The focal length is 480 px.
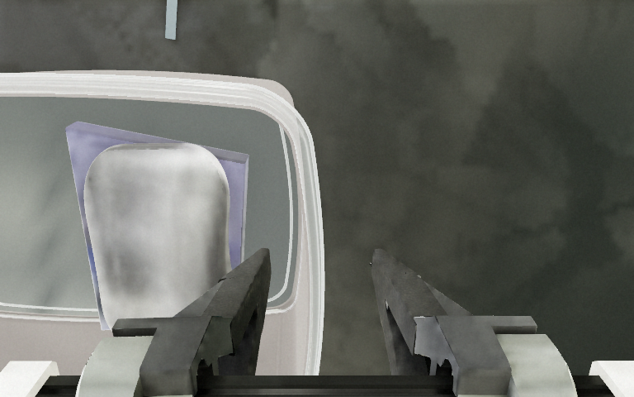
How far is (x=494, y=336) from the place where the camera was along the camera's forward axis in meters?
0.111

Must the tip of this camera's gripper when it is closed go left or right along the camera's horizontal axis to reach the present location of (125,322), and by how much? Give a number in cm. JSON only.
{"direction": "left", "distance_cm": 4.8}

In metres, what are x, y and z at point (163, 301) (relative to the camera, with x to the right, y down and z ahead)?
(-0.065, 0.044, 0.206)

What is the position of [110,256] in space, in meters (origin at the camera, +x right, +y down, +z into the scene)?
(-0.087, 0.024, 0.203)

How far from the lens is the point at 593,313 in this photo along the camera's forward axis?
27.8 cm

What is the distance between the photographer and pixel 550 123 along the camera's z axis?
9.23 inches

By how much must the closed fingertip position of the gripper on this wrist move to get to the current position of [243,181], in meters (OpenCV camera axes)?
(-0.035, -0.039, 0.032)

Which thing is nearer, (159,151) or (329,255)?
(159,151)

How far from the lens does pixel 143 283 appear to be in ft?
0.665

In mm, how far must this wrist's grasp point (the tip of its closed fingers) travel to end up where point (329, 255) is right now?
70

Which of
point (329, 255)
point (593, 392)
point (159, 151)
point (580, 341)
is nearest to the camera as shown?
point (593, 392)

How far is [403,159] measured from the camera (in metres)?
0.241

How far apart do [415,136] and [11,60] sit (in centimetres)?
19.2

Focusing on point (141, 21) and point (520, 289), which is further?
point (520, 289)

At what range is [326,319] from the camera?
27.9 cm

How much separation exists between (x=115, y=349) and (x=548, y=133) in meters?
0.213

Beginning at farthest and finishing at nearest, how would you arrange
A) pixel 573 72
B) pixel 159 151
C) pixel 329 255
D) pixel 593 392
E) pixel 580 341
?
pixel 580 341
pixel 329 255
pixel 573 72
pixel 159 151
pixel 593 392

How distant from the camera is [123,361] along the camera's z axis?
107mm

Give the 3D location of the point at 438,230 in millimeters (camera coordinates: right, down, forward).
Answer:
(65, 17, 257)

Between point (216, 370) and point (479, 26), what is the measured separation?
18.2 centimetres

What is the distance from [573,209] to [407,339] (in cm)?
15.7

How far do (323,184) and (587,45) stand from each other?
0.138 meters

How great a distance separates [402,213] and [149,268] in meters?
0.127

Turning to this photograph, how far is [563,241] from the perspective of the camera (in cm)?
26.0

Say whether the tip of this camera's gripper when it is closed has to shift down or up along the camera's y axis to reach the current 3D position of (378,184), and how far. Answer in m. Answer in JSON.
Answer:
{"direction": "up", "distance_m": 0.038}

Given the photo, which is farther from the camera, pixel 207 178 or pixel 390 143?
pixel 390 143

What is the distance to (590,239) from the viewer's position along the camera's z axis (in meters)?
0.259
